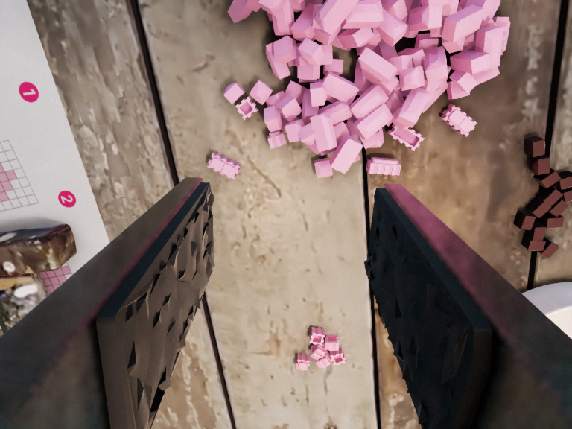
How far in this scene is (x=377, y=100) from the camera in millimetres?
165

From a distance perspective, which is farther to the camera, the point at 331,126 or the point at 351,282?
the point at 351,282

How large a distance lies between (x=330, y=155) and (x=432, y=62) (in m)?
0.06

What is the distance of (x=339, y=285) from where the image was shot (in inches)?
8.69

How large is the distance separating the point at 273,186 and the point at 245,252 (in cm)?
4.1

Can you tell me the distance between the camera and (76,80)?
185 mm

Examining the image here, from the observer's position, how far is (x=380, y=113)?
0.17 metres

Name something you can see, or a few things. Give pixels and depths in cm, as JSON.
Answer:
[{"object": "piled pink block", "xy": [410, 118], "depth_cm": 16.1}]

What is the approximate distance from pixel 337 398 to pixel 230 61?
21.2cm

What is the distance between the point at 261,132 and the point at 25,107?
4.52 inches

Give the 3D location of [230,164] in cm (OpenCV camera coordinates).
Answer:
(-2.7, -2.5, 19.1)

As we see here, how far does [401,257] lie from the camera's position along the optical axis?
0.218 feet

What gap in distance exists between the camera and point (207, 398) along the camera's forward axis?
254 mm

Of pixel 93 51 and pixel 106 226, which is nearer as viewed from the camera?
pixel 93 51

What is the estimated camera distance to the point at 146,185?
202 mm

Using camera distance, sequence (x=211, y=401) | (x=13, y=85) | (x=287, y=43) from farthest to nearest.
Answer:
(x=211, y=401)
(x=13, y=85)
(x=287, y=43)

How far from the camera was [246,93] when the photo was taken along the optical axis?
0.18m

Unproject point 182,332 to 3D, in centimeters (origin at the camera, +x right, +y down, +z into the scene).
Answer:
(-1.8, 2.1, 6.7)
